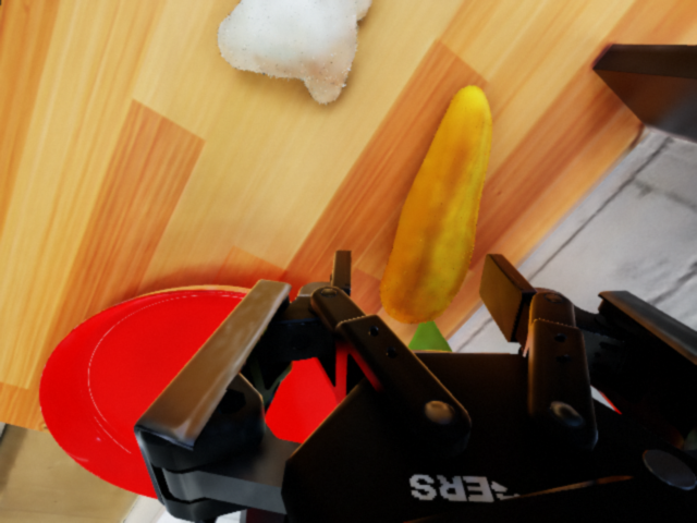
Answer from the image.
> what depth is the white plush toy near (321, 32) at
Measured from the camera, the white plush toy near (321, 32) is 10.7 cm away.
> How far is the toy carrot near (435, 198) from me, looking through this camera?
The depth of the toy carrot near (435, 198) is 14.9 cm.
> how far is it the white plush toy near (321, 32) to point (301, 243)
The actual distance between the white plush toy near (321, 32) and point (301, 243) is close to 9.8 cm.
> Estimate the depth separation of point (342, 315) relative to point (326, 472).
The range offset of point (342, 315) beyond point (326, 472) is 4.0 cm.
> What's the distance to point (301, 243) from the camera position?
The distance from the camera to point (301, 243) is 18.4 cm.
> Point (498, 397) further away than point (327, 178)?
No.
